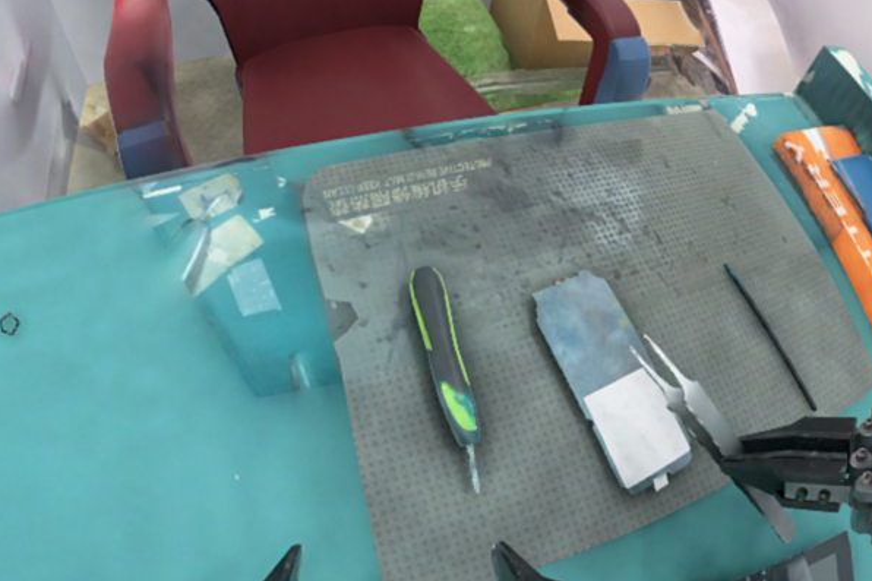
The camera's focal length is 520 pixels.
what correction lines the end effector up with the blue circuit board near column 597, row 318? horizontal and vertical
I need it in centimeters.

Right 11.1 cm, then up 5.4 cm

Lateral offset, tool tip to the silver tweezers near column 714, row 441? I need it in centimeters.

Right 13.9 cm

In the wrist cam view, is the orange packet up or down from where the gripper points, and by how much? I need it in centimeters.

Up 8.4 cm

How far is the orange packet beyond where the jaws currently end, along the gripper axis? I need it in centimeters.

12.5 cm

In order to align with the orange packet, should the arm translate left or right?

Right

how should u move the fingers to reach the surface at column 56, row 384 (side, height, depth)
I need it in centimeters.

Left 18.0 cm, then up 1.8 cm, then forward 9.4 cm

